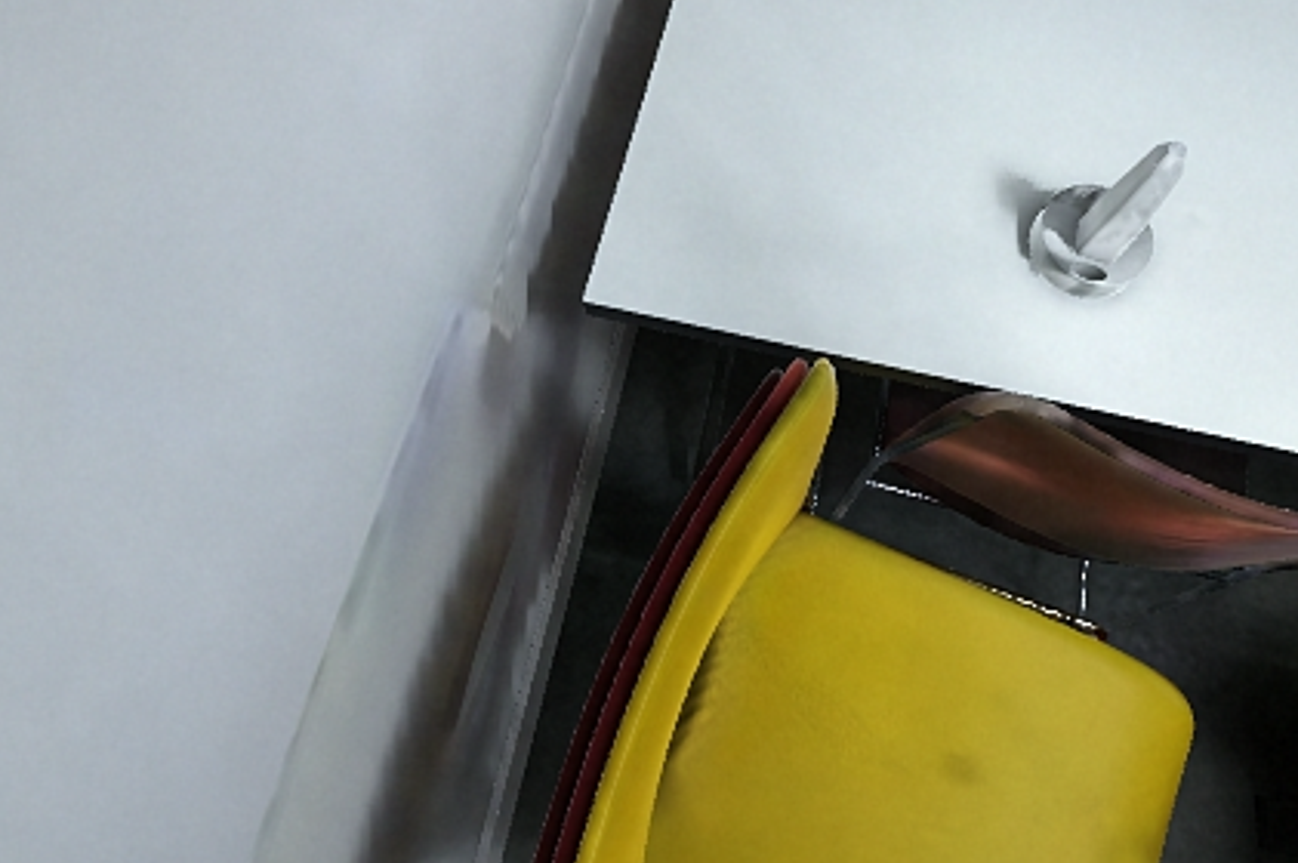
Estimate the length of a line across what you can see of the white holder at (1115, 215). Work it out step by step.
Real span ≈ 7.8 cm
Endpoints: (1101, 185), (1141, 271)
Span in the image = sqrt((1141 - 1101)^2 + (271 - 185)^2) = 95 px
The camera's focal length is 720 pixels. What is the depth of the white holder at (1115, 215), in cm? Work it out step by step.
Depth = focal length * real span / span in the image = 720 * 7.8 / 95 = 59.1 cm
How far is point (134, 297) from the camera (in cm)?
25.4
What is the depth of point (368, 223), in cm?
39.4
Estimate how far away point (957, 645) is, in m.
0.745
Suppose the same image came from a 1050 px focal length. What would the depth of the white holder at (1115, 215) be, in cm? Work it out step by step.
Depth = focal length * real span / span in the image = 1050 * 7.8 / 95 = 86.2 cm
